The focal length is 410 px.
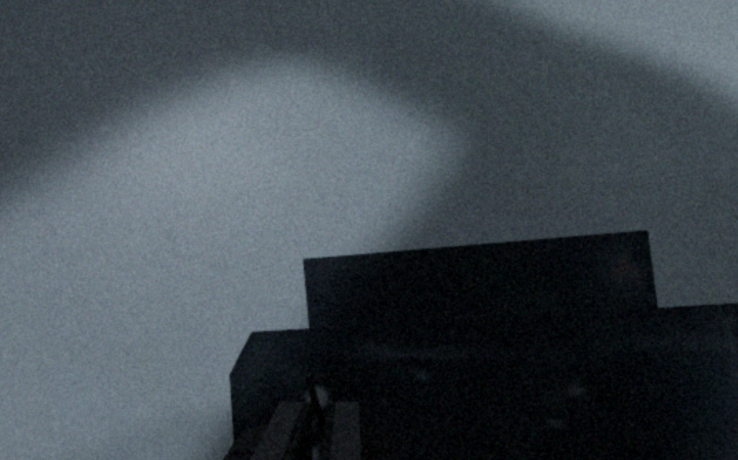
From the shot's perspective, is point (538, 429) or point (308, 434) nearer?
point (308, 434)

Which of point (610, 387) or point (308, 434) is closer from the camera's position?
point (308, 434)

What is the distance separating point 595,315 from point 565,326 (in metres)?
0.010

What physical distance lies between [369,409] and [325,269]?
43 mm

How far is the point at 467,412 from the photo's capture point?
124 mm

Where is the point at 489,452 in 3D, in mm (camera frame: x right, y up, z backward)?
(36, -66, -124)

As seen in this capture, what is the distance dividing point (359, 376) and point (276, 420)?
0.046m

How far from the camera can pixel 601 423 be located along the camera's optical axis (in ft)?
0.417

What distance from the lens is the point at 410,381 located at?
4.85 inches

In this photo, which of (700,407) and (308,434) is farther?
(700,407)

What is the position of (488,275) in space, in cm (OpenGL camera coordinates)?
(3.6, -1.4, -12.6)

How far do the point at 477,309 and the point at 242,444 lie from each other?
0.248 ft

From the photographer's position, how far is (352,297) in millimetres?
123

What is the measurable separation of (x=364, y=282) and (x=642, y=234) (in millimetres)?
87

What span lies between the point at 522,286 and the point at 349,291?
0.053 metres

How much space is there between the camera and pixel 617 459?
0.417 feet

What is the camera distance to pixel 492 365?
125 millimetres

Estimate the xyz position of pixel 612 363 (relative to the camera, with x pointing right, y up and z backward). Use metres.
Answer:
(0.074, -0.041, -0.128)

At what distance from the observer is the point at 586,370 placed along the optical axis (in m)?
0.127

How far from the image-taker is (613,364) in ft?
0.419

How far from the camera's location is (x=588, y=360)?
0.127 meters
